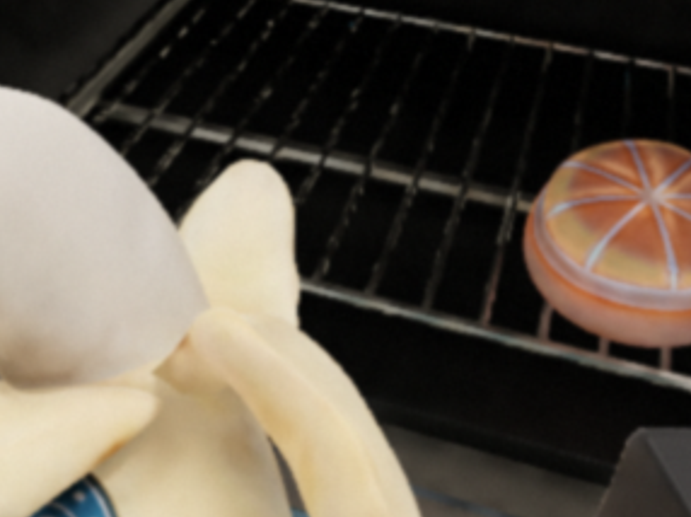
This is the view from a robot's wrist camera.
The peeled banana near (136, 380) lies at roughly 15.9 centimetres from the camera.
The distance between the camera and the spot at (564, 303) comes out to 29.2 centimetres.
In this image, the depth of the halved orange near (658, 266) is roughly 27.8 centimetres.
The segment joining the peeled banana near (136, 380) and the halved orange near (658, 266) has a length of 15.9 centimetres.
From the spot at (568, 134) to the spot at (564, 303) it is 17.1 centimetres.
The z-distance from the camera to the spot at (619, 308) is 28.3 centimetres.
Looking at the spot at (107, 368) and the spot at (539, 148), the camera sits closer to the spot at (107, 368).
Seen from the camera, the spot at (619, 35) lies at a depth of 45.4 centimetres.
